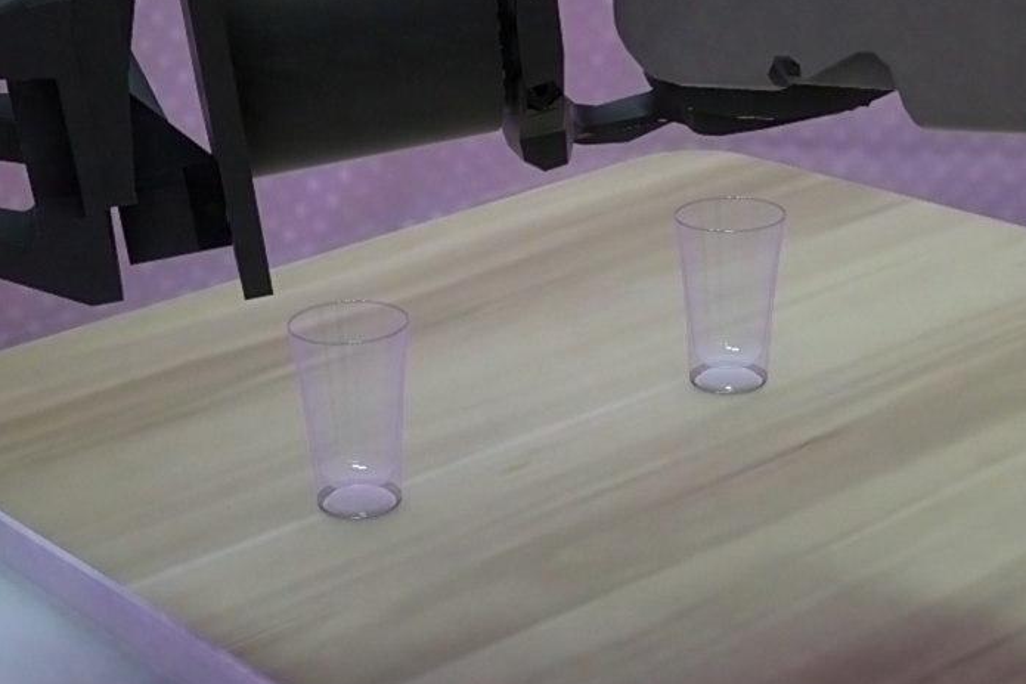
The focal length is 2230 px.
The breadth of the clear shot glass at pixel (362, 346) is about 0.03 meters.
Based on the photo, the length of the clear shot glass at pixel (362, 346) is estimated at 0.06 meters.
